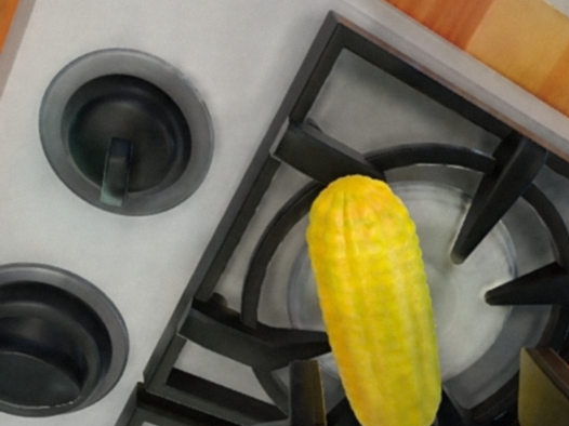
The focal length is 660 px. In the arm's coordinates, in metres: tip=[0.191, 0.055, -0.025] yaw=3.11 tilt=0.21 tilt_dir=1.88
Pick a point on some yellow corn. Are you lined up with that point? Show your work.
Yellow corn: pixel (385, 332)
Going straight down, the gripper lands at: (405, 353)
Gap right in the picture ≈ -0.005 m
Gap up in the picture ≈ 0.008 m
Picture right, in the arm's axes = (cos(yaw), sin(yaw)) = (cos(3.11), sin(3.11)) = (-1.000, 0.032)
Picture up, in the arm's axes = (-sin(yaw), cos(yaw)) = (-0.032, -1.000)
Move = gap right * picture right + gap up * picture up = -0.005 * (-1.000, 0.032) + 0.008 * (-0.032, -1.000) = (0.005, -0.008) m
Target = tip + move = (0.191, 0.055) + (0.005, -0.008) = (0.196, 0.047) m
Distance to move = sqrt(0.005^2 + (-0.008)^2) = 0.009 m
Lined up (within 0.02 m)? 0.009 < 0.02, so yes
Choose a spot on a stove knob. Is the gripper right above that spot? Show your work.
Stove knob: pixel (141, 143)
Going straight down, the gripper lands at: (405, 353)
Gap right in the picture ≈ -0.068 m
Gap up in the picture ≈ 0.054 m
Picture right, in the arm's axes = (cos(yaw), sin(yaw)) = (cos(3.11), sin(3.11)) = (-1.000, 0.032)
Picture up, in the arm's axes = (-sin(yaw), cos(yaw)) = (-0.032, -1.000)
Move = gap right * picture right + gap up * picture up = -0.068 * (-1.000, 0.032) + 0.054 * (-0.032, -1.000) = (0.066, -0.056) m
Target = tip + move = (0.191, 0.055) + (0.066, -0.056) = (0.257, -0.001) m
Distance to move = sqrt(0.066^2 + (-0.056)^2) = 0.087 m
Lined up (within 0.02 m)? 0.087 >= 0.02, so no
